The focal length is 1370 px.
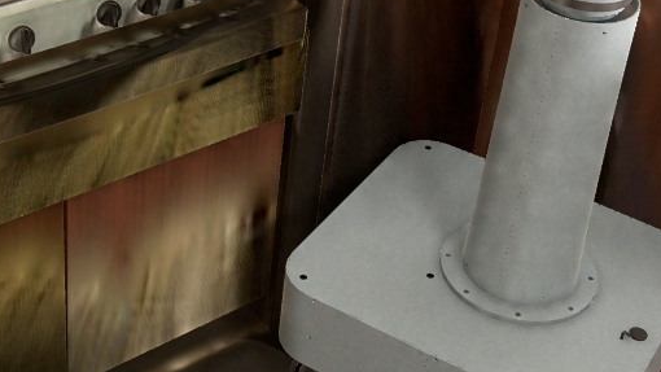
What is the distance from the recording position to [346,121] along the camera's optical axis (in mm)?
2319

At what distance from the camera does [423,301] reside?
2110mm

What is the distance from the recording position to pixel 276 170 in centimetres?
231.0

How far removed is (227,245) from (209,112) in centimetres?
31.6

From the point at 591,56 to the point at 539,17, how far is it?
0.288 ft

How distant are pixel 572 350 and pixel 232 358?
2.198 feet

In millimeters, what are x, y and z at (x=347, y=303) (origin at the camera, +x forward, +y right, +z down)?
(2088, 26, 178)

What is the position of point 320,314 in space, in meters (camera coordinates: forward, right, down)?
(2.100, -0.015, 0.194)

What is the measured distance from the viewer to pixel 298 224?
2.408 meters

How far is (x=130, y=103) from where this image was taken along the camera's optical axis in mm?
1974

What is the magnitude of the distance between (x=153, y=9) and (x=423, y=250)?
596 millimetres

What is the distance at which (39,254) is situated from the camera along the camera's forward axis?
2034mm

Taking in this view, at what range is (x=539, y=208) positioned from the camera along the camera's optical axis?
2006mm

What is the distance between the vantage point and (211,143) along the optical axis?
2.138 m

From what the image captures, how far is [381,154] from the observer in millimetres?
2439

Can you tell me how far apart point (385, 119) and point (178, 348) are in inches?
21.67

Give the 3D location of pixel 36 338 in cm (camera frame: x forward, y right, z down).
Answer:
(212.3, -45.1, 23.4)
